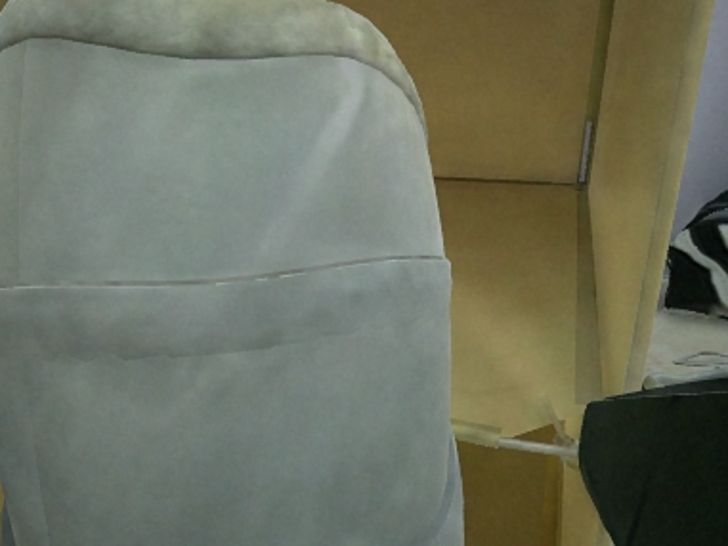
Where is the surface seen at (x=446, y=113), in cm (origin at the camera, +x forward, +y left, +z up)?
(48.2, -6.8, 13.3)

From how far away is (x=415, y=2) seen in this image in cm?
46.0

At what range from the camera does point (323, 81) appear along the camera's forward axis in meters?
0.058

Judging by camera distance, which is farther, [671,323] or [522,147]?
[671,323]

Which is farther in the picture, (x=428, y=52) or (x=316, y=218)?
(x=428, y=52)

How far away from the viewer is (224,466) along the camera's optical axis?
62 mm

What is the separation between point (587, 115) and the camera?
1.472 ft

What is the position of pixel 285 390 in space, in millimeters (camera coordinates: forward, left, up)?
(62, 8, -12)

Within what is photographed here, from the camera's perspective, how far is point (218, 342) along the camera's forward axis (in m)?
0.058

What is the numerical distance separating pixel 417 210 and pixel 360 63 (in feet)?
0.060

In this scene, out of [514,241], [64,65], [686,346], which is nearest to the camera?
[64,65]

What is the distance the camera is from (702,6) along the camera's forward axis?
0.113 metres

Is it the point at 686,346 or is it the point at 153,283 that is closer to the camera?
the point at 153,283

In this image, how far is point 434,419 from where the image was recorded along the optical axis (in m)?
0.078

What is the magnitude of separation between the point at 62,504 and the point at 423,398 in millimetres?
43

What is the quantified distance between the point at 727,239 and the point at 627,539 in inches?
24.83

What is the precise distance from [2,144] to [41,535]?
0.045 m

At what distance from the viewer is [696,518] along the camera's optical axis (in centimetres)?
6.3

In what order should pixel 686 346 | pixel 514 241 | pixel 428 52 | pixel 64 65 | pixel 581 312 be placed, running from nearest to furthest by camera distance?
pixel 64 65, pixel 581 312, pixel 514 241, pixel 428 52, pixel 686 346

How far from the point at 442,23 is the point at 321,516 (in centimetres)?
45.7

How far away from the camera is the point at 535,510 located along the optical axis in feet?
1.122

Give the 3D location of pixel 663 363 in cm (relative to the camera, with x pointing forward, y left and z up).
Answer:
(53.3, -26.9, -8.1)
